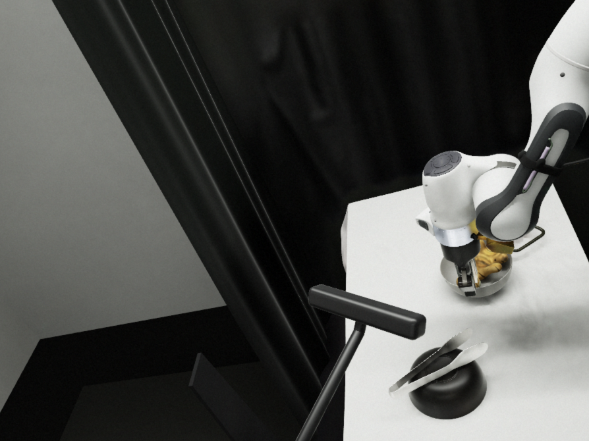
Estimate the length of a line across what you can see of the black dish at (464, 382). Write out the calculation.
Actual span: about 15.5 cm
Opposite edges: (421, 412), (486, 378)
Apparent span = sqrt((486 - 421)^2 + (412 - 378)^2) = 73 px
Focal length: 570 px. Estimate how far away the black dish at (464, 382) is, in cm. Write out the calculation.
Depth = focal length * actual span / apparent span = 570 * 15.5 / 73 = 121.0 cm
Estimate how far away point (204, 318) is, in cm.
292.7
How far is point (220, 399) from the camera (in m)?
1.690
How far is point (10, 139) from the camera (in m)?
2.411
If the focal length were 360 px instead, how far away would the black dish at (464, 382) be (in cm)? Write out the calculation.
Depth = focal length * actual span / apparent span = 360 * 15.5 / 73 = 76.4 cm
